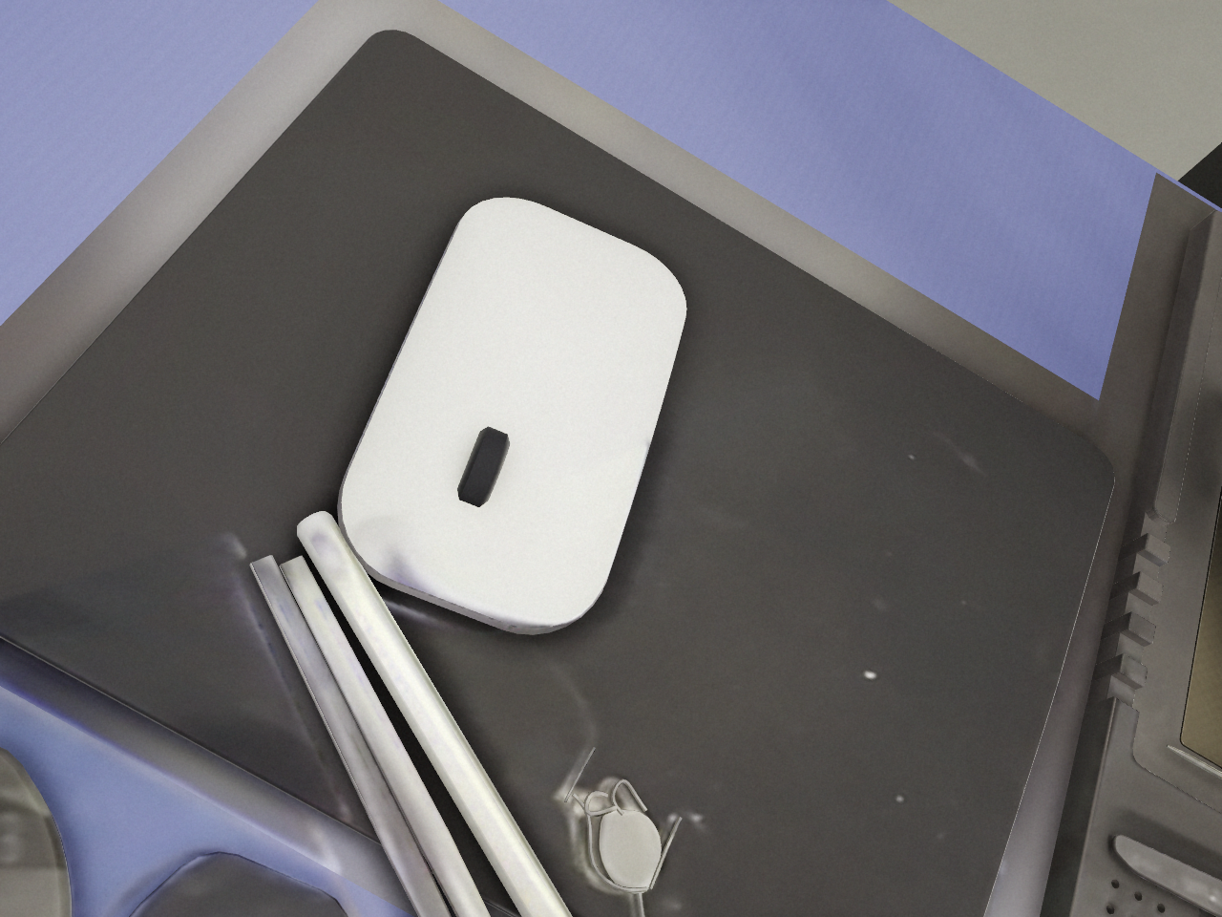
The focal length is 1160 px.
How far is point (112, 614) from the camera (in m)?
0.221
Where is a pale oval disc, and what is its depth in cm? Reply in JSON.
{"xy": [625, 837], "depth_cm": 23.2}
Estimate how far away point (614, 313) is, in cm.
26.3
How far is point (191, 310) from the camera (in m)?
0.253
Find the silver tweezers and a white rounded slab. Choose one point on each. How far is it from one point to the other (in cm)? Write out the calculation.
Silver tweezers: pixel (386, 771), depth ≈ 22.1 cm
White rounded slab: pixel (511, 448), depth ≈ 24.0 cm
Gap in the image plane ≈ 6.6 cm
Depth gap = 24.0 - 22.1 = 1.9 cm
Total distance = √(gap in the image plane² + depth gap²) = √(6.6² + 1.9²) = 6.9 cm
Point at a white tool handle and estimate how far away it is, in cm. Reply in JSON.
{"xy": [434, 715], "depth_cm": 22.3}
